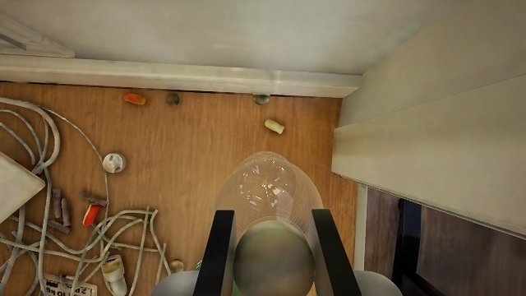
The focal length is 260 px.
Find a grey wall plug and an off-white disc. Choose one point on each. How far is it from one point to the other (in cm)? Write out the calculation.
Grey wall plug: pixel (57, 195), depth ≈ 32.9 cm
Off-white disc: pixel (111, 165), depth ≈ 32.8 cm
Gap in the image plane ≈ 8.0 cm
Depth gap = 32.9 − 32.8 = 0.1 cm
Total distance = √(gap in the image plane² + depth gap²) = √(8.0² + 0.1²) = 8.0 cm
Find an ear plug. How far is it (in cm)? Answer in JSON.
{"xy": [91, 210], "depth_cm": 32.6}
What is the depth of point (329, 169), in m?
0.342
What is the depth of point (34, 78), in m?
0.315
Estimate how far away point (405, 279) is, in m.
0.951
